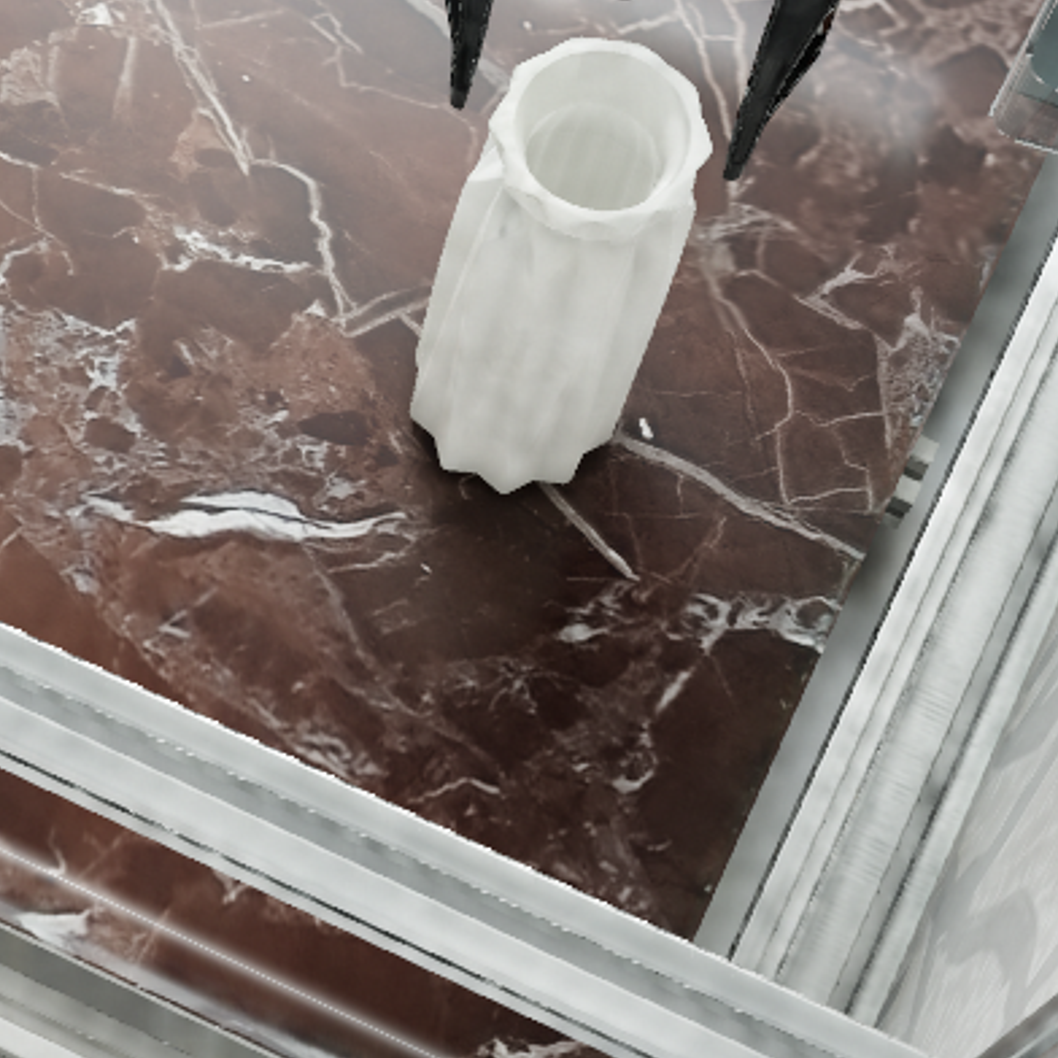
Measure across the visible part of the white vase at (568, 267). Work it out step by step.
Physical span: about 7.9 cm
Edges: (450, 225), (663, 302)
Span in pixels = sqrt((663 - 450)^2 + (302 - 225)^2) = 226 px
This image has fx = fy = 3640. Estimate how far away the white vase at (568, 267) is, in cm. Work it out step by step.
Depth = focal length * physical span / span in pixels = 3640 * 7.9 / 226 = 127.2 cm
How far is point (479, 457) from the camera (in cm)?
140.7
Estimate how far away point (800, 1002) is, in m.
0.958
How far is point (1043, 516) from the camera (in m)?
1.470
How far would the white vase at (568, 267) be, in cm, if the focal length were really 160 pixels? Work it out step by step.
Depth = focal length * physical span / span in pixels = 160 * 7.9 / 226 = 5.6 cm
